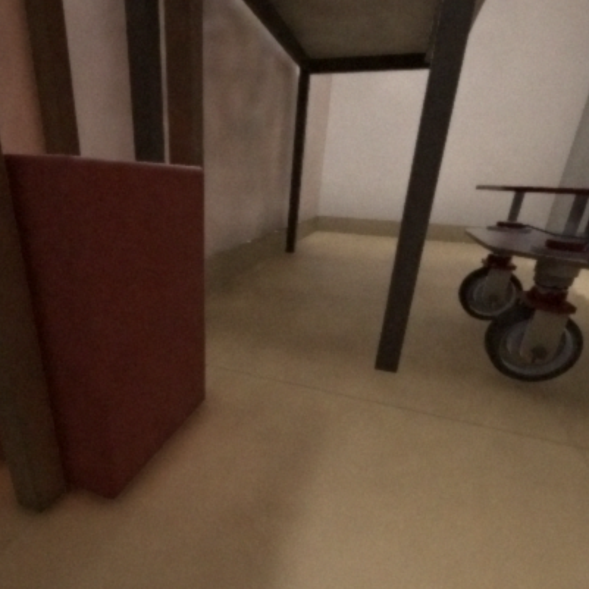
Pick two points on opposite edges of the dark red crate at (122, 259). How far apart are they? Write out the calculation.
Actual span ≈ 32.2 cm
Opposite edges: (103, 158), (109, 499)
Span in the image = √((109 - 103)² + (499 - 158)²) = 341 px
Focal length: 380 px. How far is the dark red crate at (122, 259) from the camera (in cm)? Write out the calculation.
Depth = focal length · actual span / span in the image = 380 · 32.2 / 341 = 35.9 cm
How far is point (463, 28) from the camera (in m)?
0.503
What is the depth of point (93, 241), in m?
0.304
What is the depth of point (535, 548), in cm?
36.7
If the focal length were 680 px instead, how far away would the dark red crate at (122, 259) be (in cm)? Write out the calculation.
Depth = focal length · actual span / span in the image = 680 · 32.2 / 341 = 64.2 cm
